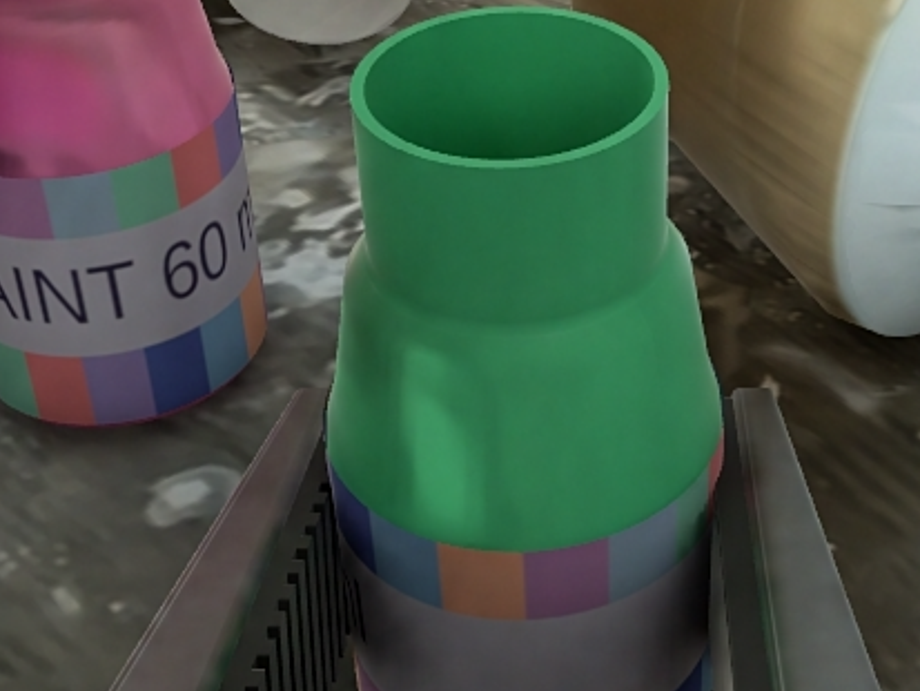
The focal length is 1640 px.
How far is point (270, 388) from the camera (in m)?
0.232
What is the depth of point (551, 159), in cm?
13.4
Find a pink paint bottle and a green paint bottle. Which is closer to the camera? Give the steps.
Pink paint bottle: pixel (70, 317), depth ≈ 21.2 cm
Green paint bottle: pixel (542, 244), depth ≈ 13.7 cm
Comparison: 13.7 < 21.2
Closer to the camera: green paint bottle
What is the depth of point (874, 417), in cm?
22.8
